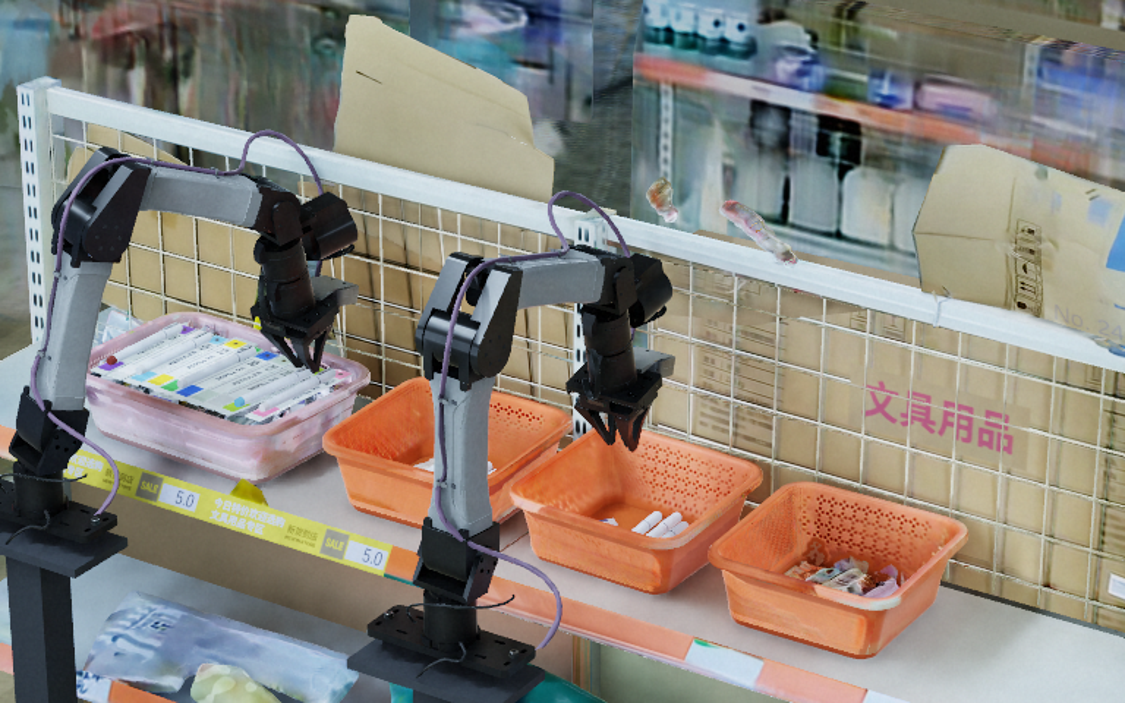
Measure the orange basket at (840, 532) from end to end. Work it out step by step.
Physical span ≈ 27.4 cm
Opposite edges: (717, 539), (935, 597)
Span in pixels = sqrt((935 - 717)^2 + (597 - 539)^2) = 226 px
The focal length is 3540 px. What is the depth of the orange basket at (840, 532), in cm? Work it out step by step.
Distance = focal length * physical span / span in pixels = 3540 * 27.4 / 226 = 429.2 cm
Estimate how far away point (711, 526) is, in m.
4.326
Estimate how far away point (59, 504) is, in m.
4.404
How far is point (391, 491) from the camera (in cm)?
444.1
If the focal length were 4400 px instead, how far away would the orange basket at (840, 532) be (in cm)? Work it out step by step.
Distance = focal length * physical span / span in pixels = 4400 * 27.4 / 226 = 533.5 cm
